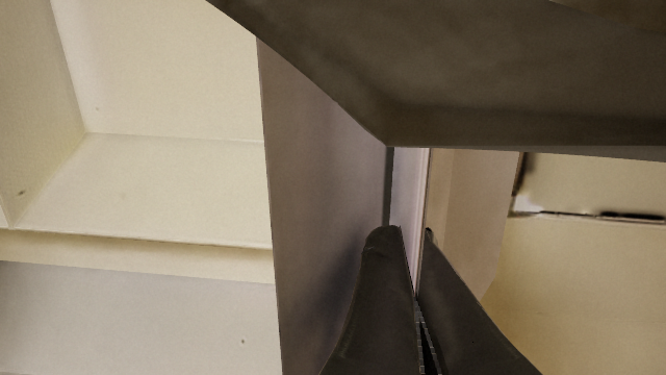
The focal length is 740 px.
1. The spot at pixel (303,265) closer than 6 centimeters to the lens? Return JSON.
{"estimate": false}
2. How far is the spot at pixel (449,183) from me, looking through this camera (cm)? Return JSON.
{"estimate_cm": 17.7}
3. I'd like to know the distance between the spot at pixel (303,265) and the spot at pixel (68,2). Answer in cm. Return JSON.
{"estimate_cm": 34.7}
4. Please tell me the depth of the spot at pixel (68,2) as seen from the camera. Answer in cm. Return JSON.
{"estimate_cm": 38.8}
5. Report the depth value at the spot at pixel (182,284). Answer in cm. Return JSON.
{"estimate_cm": 49.5}
